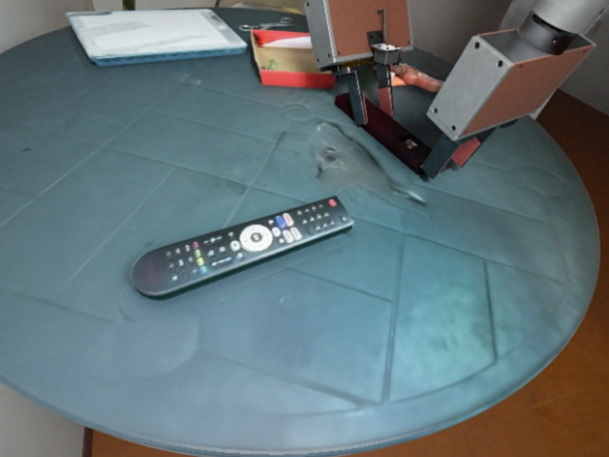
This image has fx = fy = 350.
[request] Which one is less deep in the scene, pixel (171,392) or pixel (302,190)? Tell me briefly.
[reply] Pixel (171,392), it seems.
[request] What's the camera's distance to the white rectangular slab at pixel (163,30)? Answer in a sentence.
[reply] It's roughly 0.629 m from the lens.
[request] How far from the long dark maroon bar at pixel (376,127) is the white rectangular slab at pixel (163,30)? Tell me briefly.
[reply] roughly 0.433 m
[request] Could you work out the distance between pixel (359,272) and the remote control at pixel (167,283)? Tell me briefly.
[reply] approx 0.181 m
[request] Not the pixel distance, the real one: how far is pixel (302,190) from pixel (322,79)? Tell me briefly.
[reply] Roughly 0.265 m in a straight line.
[request] Answer this for the image: pixel (117,396) closer to the camera than the remote control at pixel (167,283)?
[reply] Yes
[request] Is the long dark maroon bar at pixel (376,127) out past 0.27 m from the camera?
[reply] Yes
